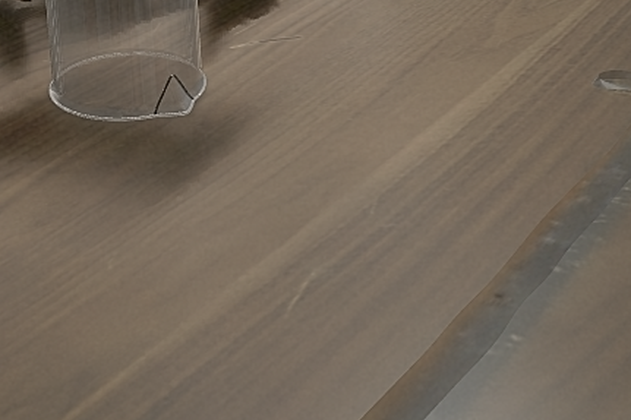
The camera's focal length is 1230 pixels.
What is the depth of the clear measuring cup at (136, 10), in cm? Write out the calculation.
Actual span ≈ 6.8 cm
Opposite edges: (47, 16), (197, 7)
Span in pixels = √((197 − 47)² + (16 − 7)²) = 150 px
Distance = focal length × actual span / span in pixels = 1230 × 6.8 / 150 = 55.8 cm
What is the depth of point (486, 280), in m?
0.44
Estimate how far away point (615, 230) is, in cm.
46.8
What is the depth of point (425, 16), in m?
0.66
